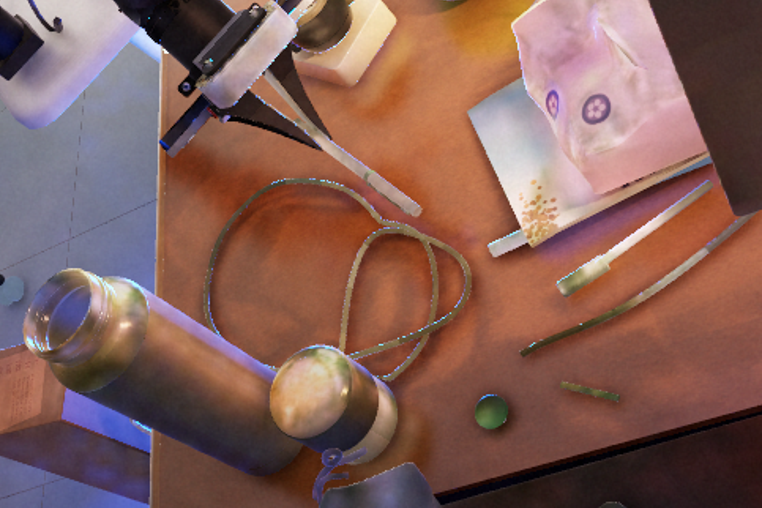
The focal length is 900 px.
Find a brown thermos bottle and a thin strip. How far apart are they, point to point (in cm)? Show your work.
Brown thermos bottle: pixel (231, 410), depth: about 56.9 cm
Thin strip: pixel (650, 291), depth: about 54.6 cm
Offset in the image plane: about 26.7 cm
Depth offset = 56.9 - 54.6 = 2.3 cm
Straight-line distance = sqrt(offset in the image plane^2 + depth offset^2) = sqrt(26.7^2 + 2.3^2) = 26.8 cm
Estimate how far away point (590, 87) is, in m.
0.551
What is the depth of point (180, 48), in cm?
66.6
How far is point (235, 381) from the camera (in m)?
0.571
